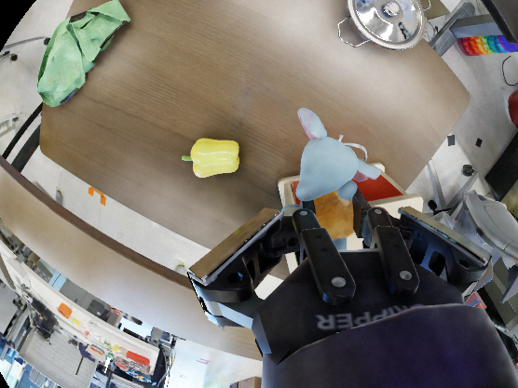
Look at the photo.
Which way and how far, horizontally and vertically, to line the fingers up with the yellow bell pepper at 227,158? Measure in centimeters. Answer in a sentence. You point straight at the yellow bell pepper at 227,158 after moving 10.0 centimetres to the left and 0.7 centimetres up.
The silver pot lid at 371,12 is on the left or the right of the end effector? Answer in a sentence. From the hand's current position, the silver pot lid at 371,12 is to the right.
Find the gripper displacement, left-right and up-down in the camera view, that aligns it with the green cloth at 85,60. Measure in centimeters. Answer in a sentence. Before approaching the green cloth at 85,60, the arm must first move 30.6 centimetres to the left and 17.3 centimetres up.
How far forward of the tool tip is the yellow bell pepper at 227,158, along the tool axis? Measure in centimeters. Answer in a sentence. Moving straight along its axis, the tool tip reaches the level of the yellow bell pepper at 227,158 after 9.5 centimetres.
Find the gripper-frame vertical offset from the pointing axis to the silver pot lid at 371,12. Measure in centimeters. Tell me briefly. You'd move 18.1 centimetres up.
